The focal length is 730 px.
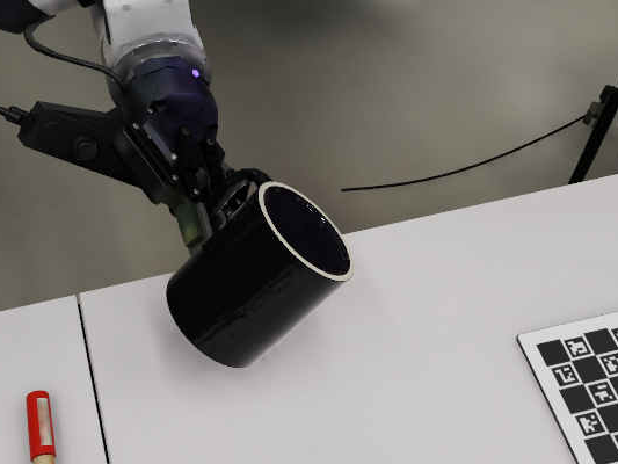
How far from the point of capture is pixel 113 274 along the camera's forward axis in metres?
1.478

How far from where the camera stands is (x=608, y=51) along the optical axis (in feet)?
7.054

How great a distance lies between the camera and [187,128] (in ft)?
1.846

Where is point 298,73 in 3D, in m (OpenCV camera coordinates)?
(-0.028, -0.422, 1.955)

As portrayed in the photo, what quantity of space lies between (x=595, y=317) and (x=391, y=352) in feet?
0.547

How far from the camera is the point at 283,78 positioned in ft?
6.354

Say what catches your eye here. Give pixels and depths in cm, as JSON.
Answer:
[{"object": "mug", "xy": [224, 314], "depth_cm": 45.4}]

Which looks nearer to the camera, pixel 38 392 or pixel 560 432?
pixel 38 392

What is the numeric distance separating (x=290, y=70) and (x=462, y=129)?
479 millimetres

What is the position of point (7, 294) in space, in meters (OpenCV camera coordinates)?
(-0.592, 0.122, 1.424)

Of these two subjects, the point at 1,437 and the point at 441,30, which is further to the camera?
the point at 441,30

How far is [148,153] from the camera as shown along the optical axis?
0.517m

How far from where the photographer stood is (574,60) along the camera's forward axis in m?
2.105

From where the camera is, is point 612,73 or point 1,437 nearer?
point 1,437

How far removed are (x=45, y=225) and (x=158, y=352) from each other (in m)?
1.102

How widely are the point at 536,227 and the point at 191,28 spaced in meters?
0.344

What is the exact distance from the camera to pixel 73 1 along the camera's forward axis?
0.595 m

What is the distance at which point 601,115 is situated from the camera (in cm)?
79.7
